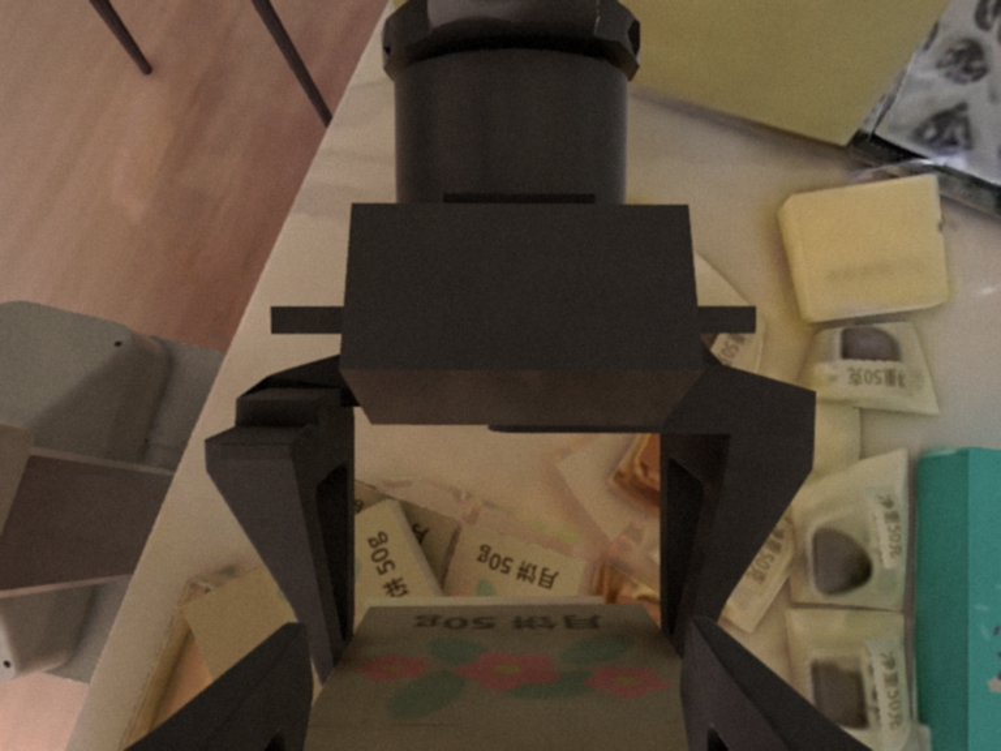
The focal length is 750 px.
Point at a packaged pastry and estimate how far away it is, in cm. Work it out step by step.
Pixel: (868, 372)
Opposite edges: (808, 356), (926, 368)
Size in pixels = sqrt((926 - 808)**2 + (368 - 356)**2) = 119 px
True size ~ 9.7 cm
Depth = focal length * true size / size in pixels = 750 * 9.7 / 119 = 61.1 cm
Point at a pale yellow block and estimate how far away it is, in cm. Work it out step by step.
Pixel: (862, 271)
Opposite edges: (788, 262), (943, 238)
Size in pixels = sqrt((943 - 788)**2 + (262 - 238)**2) = 157 px
True size ~ 12.5 cm
Depth = focal length * true size / size in pixels = 750 * 12.5 / 157 = 59.7 cm
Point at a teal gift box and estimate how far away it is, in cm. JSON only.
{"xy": [937, 716], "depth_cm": 54.4}
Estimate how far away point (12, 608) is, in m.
0.92
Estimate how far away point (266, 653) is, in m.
0.10
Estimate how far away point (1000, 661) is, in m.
0.52
